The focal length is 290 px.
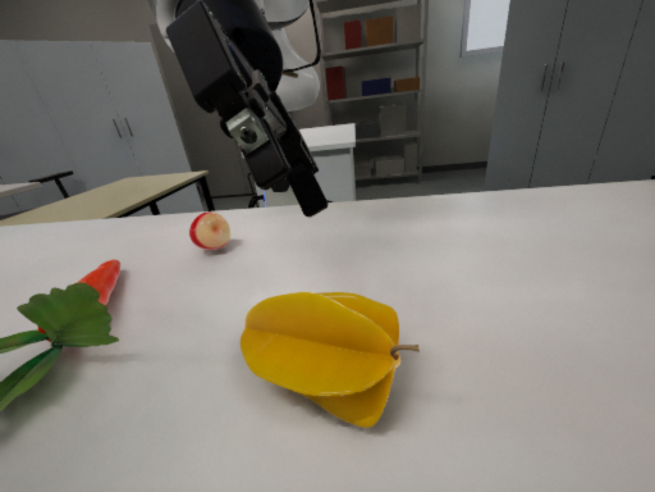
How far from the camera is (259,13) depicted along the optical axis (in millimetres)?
221

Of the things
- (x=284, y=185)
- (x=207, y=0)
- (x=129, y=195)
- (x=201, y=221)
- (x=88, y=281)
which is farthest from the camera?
(x=129, y=195)

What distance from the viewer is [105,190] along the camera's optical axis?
1267 mm

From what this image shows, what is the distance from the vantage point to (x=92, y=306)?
0.723 feet

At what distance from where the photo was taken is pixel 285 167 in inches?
6.42

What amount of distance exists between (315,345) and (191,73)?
6.77 inches

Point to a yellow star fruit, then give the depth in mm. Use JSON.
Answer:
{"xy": [344, 342], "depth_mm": 174}

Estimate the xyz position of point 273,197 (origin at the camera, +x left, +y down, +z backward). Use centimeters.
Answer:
(15.3, -13.5, -81.0)

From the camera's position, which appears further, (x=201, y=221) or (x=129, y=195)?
(x=129, y=195)

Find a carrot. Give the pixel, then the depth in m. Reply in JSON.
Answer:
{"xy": [86, 326], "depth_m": 0.230}

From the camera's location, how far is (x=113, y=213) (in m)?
0.91

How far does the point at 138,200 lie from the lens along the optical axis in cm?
103.1

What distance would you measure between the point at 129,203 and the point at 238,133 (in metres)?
1.07

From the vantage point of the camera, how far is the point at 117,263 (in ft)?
1.28

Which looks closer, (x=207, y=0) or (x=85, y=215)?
(x=207, y=0)

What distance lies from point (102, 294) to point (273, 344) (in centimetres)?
23.4

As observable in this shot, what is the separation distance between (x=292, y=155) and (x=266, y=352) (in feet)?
0.52

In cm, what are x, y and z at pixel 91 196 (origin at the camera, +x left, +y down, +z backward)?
(96.8, -20.2, -117.8)

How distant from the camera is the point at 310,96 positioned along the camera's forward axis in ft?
2.36
